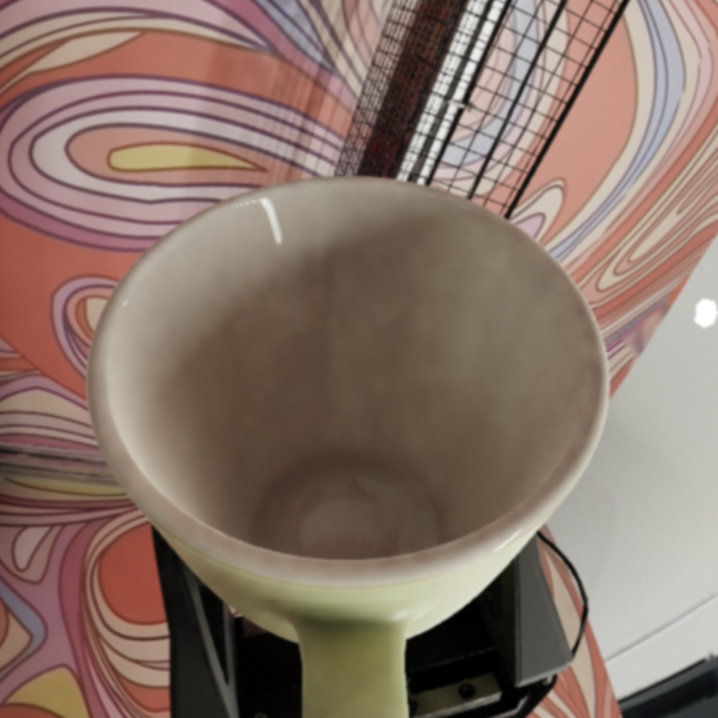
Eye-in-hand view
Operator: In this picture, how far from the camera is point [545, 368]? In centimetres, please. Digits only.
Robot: 10
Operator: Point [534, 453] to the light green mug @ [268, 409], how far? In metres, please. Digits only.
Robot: 0.08
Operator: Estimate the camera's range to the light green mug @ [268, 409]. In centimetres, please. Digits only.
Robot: 15
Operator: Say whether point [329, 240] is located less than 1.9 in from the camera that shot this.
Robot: nope
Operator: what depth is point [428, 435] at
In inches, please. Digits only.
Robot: 6
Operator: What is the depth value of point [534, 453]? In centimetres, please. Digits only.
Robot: 10
